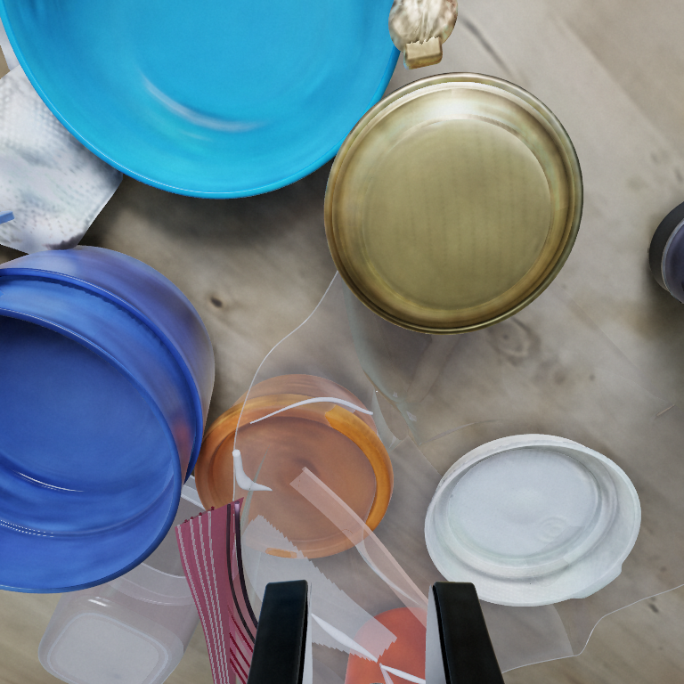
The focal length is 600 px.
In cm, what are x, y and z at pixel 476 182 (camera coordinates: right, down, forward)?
(3.6, -4.3, 16.2)

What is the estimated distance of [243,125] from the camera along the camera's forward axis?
21.3cm

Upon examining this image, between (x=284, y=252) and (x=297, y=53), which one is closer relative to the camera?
(x=297, y=53)

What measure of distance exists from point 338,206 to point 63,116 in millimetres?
88

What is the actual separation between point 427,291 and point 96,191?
0.127 m

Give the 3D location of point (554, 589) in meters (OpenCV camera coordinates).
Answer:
(0.103, 0.120, 0.292)

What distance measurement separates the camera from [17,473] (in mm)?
243

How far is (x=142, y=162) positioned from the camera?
0.628 feet

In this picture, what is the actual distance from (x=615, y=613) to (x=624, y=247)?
20.3 centimetres

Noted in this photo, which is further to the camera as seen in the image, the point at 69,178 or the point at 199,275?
the point at 199,275

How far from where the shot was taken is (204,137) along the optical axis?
0.697 feet

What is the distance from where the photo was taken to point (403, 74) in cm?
21.4

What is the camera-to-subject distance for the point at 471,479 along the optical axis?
0.281 m

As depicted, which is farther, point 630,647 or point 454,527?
point 630,647

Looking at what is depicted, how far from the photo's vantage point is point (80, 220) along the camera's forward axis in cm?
21.8

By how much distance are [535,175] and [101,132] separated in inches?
5.22

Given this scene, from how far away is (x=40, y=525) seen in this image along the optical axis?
0.753 ft

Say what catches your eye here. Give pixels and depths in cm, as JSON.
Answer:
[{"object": "gold container", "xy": [471, 221], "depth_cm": 16.6}, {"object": "small white plastic lid", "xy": [506, 485], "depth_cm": 28.1}, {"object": "blue container", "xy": [197, 359], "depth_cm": 22.0}]
